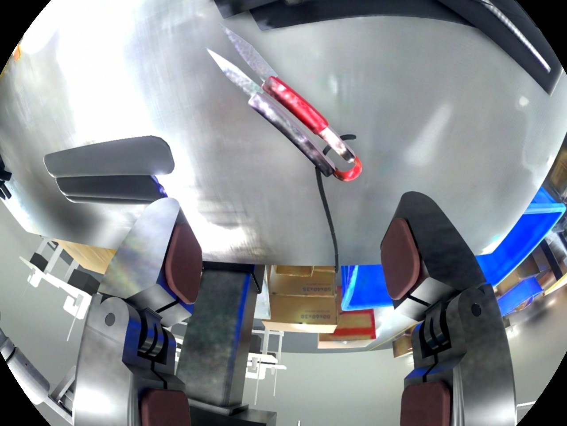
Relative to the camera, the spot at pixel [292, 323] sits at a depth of 58.0 in.
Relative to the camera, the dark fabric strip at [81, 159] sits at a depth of 5.7 in.
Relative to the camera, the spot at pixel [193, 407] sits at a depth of 10.2 in.
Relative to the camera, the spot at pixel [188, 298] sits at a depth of 3.1 in.
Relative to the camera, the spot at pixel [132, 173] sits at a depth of 6.2 in.
